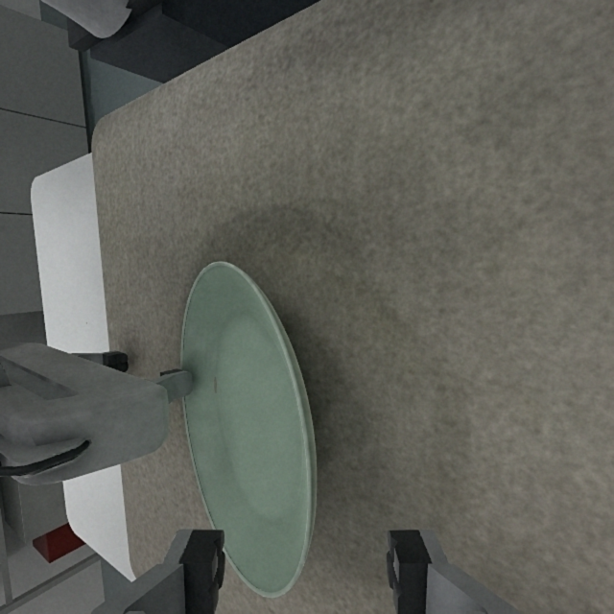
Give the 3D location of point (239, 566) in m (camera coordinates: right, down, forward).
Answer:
(-0.040, 0.152, 0.241)

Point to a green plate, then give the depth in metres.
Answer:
(271, 505), 0.230 metres

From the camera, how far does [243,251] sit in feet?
0.859

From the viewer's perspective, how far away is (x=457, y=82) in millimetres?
172

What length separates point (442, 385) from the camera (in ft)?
0.623

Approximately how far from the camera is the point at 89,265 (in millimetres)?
509

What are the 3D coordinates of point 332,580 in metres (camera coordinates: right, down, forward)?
(0.015, 0.164, 0.246)

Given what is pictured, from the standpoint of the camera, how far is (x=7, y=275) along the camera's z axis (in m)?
1.622

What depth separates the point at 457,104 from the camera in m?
0.172

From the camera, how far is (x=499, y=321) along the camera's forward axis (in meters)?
0.172

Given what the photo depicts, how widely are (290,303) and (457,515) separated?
0.137m

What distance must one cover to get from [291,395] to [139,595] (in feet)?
0.352

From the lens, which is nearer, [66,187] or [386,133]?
[386,133]

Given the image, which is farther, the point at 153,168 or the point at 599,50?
the point at 153,168

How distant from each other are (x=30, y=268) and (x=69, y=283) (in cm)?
140.1

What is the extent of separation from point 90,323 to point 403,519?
46.2cm

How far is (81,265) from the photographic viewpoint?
524 millimetres

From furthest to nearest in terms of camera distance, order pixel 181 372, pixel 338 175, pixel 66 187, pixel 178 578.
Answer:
pixel 66 187 > pixel 181 372 > pixel 338 175 > pixel 178 578
